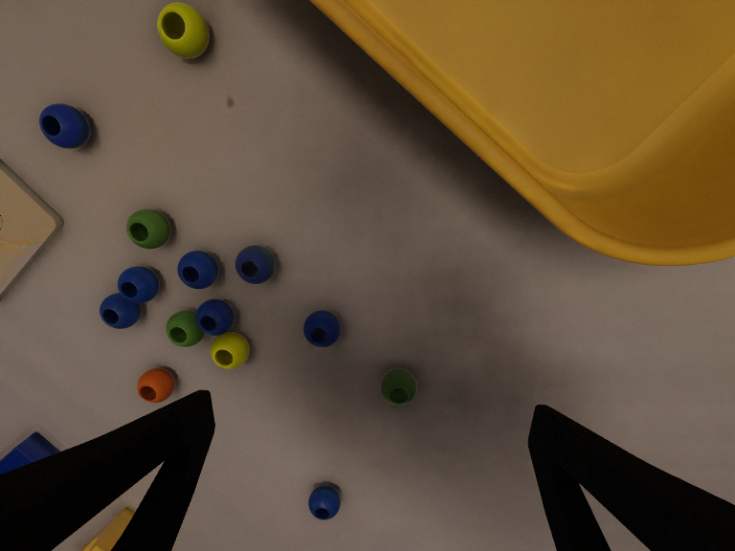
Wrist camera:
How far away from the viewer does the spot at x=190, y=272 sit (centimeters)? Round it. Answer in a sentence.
The range from the camera to the spot at x=190, y=272 is 19 cm.

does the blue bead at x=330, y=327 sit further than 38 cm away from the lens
No.

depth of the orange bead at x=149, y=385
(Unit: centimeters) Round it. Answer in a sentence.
The distance between the lens and the orange bead at x=149, y=385 is 21 cm.

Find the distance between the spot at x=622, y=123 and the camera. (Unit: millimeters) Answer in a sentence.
In camera coordinates, the spot at x=622, y=123 has a depth of 161 mm.

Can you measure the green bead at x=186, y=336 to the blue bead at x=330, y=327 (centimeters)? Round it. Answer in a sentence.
Measured point to point, the green bead at x=186, y=336 and the blue bead at x=330, y=327 are 8 cm apart.

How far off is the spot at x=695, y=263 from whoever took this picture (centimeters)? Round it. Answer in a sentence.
The camera sees the spot at x=695, y=263 at a depth of 11 cm.

